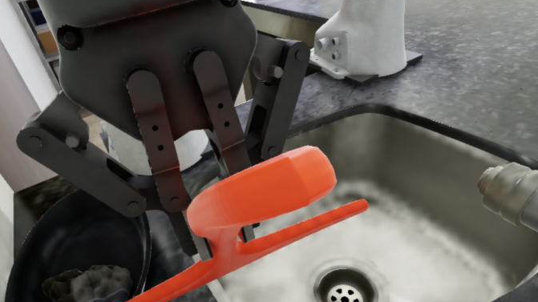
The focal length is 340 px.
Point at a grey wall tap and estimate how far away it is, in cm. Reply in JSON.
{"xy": [524, 196], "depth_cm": 17.8}
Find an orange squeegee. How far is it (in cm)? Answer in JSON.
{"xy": [216, 211], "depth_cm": 7.1}
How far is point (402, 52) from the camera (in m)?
0.67
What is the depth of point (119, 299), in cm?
34.6
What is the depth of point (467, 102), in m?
0.56
